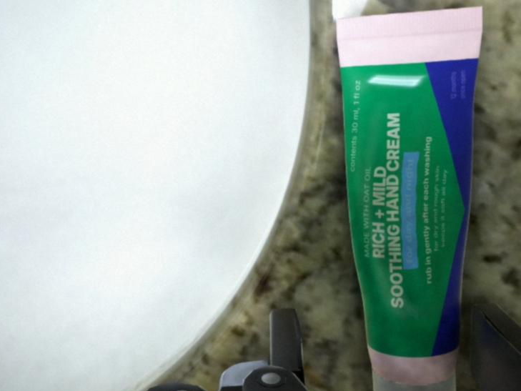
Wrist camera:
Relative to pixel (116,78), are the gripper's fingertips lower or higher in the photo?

In the photo, the gripper's fingertips appear lower than pixel (116,78).

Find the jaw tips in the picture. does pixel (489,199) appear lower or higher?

Pixel (489,199) is higher in the picture.

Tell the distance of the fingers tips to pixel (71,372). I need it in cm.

That's about 14.5 centimetres.

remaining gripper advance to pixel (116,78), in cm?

Something like 14.2 centimetres.

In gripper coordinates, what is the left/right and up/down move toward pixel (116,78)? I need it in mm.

The gripper should go 111 millimetres left and 73 millimetres up.

